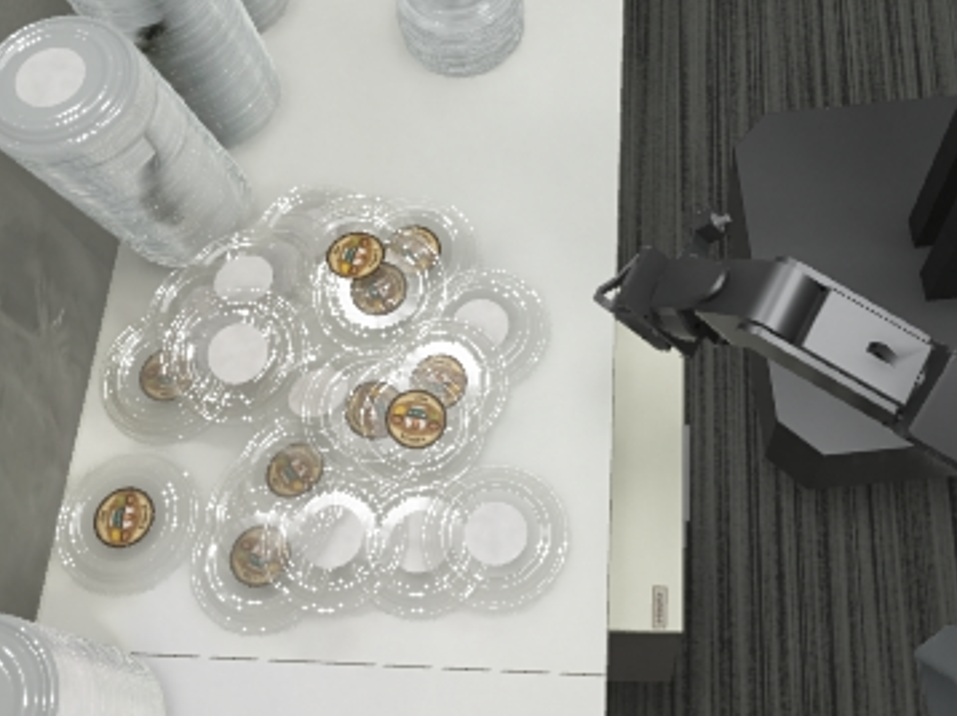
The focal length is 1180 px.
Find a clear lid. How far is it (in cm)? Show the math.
Location: (287, 511)
Endpoints: (251, 585), (288, 459)
Size in pixels = √((288 − 251)² + (585 − 459)²) = 131 px
True size ≈ 12.8 cm
Depth = focal length × true size / size in pixels = 1180 × 12.8 / 131 = 115.3 cm
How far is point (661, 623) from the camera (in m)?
1.301
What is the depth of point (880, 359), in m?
0.976
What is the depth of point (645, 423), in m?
1.401
